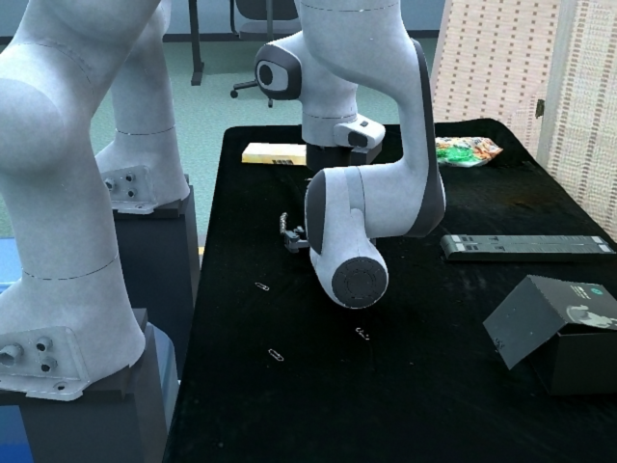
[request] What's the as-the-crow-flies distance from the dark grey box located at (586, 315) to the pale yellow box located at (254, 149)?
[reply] That's roughly 90.1 cm.
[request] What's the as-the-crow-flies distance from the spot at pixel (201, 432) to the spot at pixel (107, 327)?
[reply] That's roughly 17.1 cm.
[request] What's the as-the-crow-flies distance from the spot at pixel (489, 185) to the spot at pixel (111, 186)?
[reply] That's roughly 76.0 cm.
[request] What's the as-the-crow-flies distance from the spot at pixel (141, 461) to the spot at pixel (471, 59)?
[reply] That's roughly 165.0 cm.
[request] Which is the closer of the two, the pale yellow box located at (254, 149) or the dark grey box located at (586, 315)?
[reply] the dark grey box
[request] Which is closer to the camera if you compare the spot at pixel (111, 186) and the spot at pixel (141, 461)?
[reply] The closer one is the spot at pixel (141, 461).
